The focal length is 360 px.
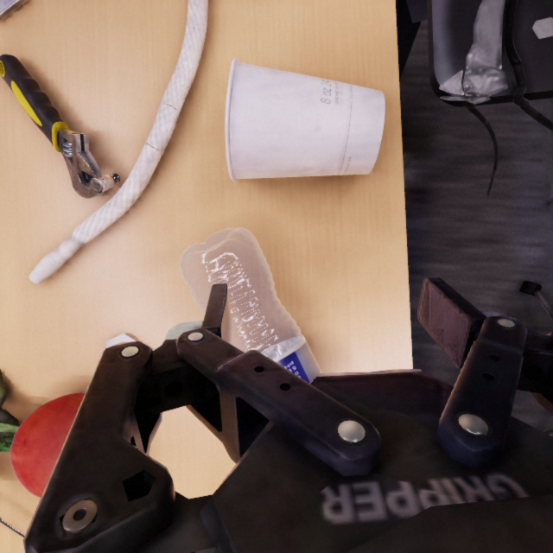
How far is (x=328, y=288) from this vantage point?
1.033 feet

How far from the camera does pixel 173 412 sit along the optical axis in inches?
13.35

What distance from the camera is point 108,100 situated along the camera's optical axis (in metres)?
0.34

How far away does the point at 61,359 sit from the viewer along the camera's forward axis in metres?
0.36

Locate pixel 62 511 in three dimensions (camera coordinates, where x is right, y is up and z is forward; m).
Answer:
(-0.037, -0.041, 0.062)

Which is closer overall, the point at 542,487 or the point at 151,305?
the point at 542,487

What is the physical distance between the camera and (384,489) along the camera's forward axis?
6.7cm

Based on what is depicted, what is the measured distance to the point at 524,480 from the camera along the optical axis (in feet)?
0.23

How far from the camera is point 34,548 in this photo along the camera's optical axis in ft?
0.19

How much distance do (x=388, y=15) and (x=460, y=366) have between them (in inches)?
12.08

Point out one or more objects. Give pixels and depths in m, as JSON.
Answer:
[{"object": "white flexible tube", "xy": [100, 219], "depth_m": 0.328}, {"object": "white cup", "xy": [340, 135], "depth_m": 0.248}]

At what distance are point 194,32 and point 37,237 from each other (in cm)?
24.4

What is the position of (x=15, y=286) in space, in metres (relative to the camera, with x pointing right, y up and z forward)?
(-0.263, -0.010, 0.362)

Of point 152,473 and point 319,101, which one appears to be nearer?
point 152,473

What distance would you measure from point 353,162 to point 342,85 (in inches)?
2.07

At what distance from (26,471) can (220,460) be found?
0.15 m

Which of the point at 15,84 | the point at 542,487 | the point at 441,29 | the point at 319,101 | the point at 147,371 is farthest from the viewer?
the point at 15,84

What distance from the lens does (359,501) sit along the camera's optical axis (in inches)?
2.56
